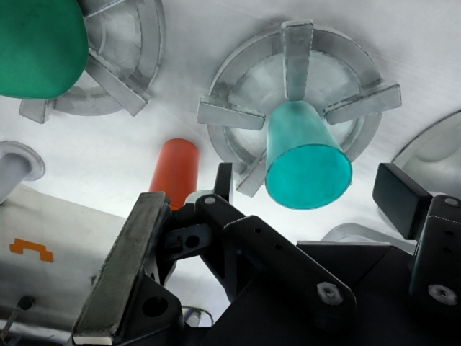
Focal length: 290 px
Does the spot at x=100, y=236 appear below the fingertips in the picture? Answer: Yes.
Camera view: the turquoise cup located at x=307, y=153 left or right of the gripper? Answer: Hmm, right.
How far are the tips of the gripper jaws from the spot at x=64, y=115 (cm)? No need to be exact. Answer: 19 centimeters in a straight line.
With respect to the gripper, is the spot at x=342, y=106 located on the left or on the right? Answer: That's right.
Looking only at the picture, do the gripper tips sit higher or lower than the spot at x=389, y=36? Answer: The gripper tips are lower in the picture.
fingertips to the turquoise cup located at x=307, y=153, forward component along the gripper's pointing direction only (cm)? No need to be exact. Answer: 5 centimeters along the approach axis.
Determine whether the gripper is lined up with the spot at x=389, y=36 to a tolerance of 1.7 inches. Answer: No.
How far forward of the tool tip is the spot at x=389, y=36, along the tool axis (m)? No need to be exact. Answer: 0.06 meters or so.
